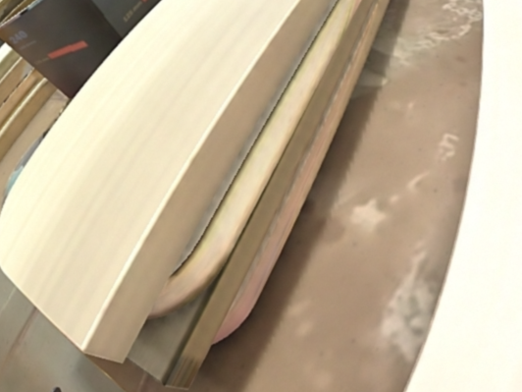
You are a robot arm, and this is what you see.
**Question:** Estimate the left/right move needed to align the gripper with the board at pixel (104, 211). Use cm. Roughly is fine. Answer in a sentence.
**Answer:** The side-to-side move that centers the gripper on the board at pixel (104, 211) is 3 centimetres to the left.

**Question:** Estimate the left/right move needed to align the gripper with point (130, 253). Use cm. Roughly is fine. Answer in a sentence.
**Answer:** The side-to-side move that centers the gripper on point (130, 253) is 2 centimetres to the left.

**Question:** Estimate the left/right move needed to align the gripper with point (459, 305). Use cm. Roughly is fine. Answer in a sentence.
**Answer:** The side-to-side move that centers the gripper on point (459, 305) is 9 centimetres to the right.

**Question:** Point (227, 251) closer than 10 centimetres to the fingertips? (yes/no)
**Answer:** yes

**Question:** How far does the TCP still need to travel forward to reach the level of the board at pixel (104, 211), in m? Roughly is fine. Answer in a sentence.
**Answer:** Along the gripper's pointing direction, the board at pixel (104, 211) lies ahead of the fingertips by 0.03 metres.

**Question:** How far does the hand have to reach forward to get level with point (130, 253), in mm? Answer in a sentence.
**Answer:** Point (130, 253) lies ahead of the gripper tips, along the gripper axis, by 16 millimetres.

